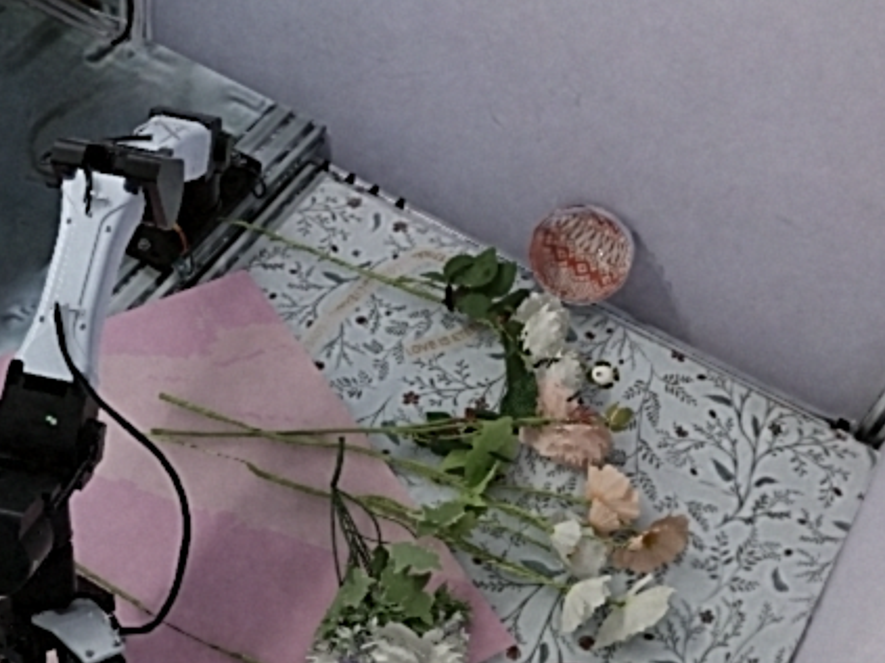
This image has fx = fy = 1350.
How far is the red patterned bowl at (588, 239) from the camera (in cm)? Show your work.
Physical span ≈ 11.4 cm
Edges: (545, 217), (616, 289)
Span in the image = √((616 - 545)² + (289 - 217)²) = 101 px
Depth = focal length · physical span / span in the image = 1350 · 11.4 / 101 = 152.4 cm
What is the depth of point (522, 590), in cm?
131.6
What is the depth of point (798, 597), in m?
1.342
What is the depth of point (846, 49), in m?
1.237
